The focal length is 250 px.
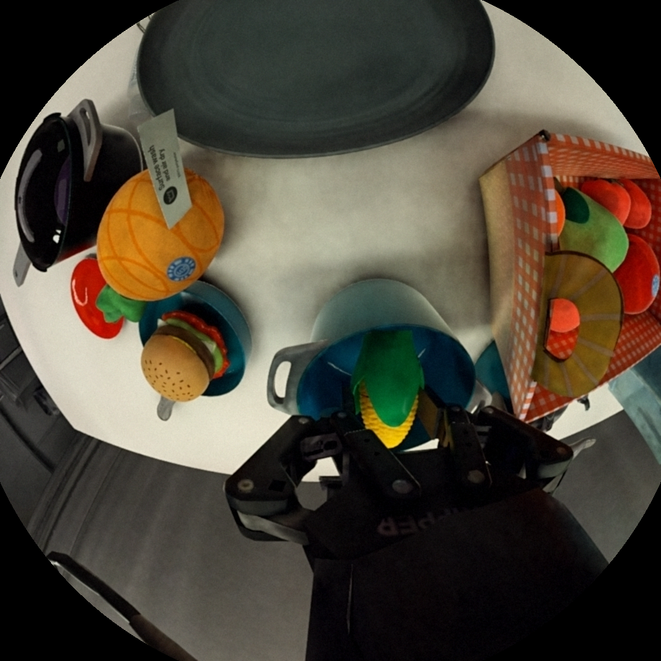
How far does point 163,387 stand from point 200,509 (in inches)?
35.35

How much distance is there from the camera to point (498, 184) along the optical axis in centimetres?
11.1

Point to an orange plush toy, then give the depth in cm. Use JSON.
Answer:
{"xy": [173, 204], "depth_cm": 9.6}

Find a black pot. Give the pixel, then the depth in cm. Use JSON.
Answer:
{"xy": [99, 172], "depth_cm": 8.7}

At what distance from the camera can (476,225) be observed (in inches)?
6.35

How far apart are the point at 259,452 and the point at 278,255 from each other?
0.142 meters

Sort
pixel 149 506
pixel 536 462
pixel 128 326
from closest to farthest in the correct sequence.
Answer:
pixel 536 462, pixel 128 326, pixel 149 506

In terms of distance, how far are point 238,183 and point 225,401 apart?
228 mm

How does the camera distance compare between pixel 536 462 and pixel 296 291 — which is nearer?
pixel 536 462

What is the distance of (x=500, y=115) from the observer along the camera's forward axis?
0.110 meters

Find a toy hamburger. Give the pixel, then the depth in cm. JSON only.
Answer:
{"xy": [178, 336], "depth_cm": 17.0}

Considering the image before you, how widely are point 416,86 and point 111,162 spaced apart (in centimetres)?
21.4

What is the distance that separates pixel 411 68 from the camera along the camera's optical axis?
0.322 feet

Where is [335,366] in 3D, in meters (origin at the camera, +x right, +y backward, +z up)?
(0.004, -0.231, -0.034)

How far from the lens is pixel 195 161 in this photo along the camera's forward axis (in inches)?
5.58

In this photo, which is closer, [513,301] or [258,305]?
[513,301]

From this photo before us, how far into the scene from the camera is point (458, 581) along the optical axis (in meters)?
0.020

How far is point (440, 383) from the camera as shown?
0.184m

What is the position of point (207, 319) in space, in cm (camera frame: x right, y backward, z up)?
(-11.2, -21.0, 1.0)

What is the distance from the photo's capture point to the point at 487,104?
0.354ft
